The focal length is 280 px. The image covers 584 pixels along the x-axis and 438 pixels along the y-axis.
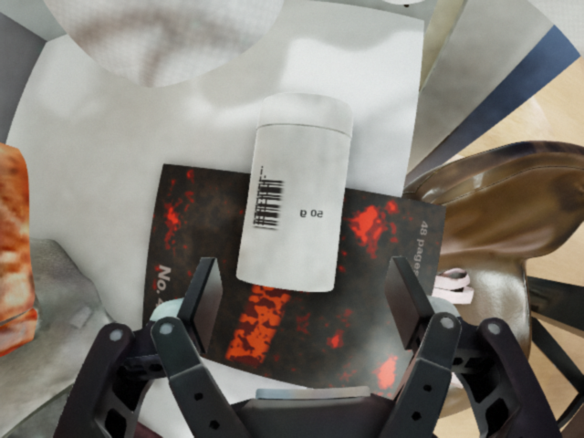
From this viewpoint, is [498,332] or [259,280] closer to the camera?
[498,332]

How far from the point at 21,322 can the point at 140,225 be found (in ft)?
0.436

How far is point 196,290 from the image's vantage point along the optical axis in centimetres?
9.8

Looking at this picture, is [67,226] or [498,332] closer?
[498,332]

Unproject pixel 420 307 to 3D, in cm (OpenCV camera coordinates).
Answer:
(4.7, 3.2, 9.0)

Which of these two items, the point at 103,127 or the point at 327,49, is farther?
the point at 103,127

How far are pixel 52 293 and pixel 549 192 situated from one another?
52.7 centimetres

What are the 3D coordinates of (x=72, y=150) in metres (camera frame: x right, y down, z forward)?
(-0.240, -0.075, 0.228)

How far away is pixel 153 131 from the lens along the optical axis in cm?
20.8

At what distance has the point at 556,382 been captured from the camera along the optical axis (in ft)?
2.592

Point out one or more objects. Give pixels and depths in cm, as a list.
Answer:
- white cylindrical container (301,199): 14.5 cm

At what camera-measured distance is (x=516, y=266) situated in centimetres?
49.3

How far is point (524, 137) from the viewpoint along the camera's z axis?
92.3 centimetres

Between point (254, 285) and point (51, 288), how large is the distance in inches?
6.59

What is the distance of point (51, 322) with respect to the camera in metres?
0.122

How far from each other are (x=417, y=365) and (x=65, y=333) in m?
0.196

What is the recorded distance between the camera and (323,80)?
0.186 m

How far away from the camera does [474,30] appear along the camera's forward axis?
18.3 centimetres
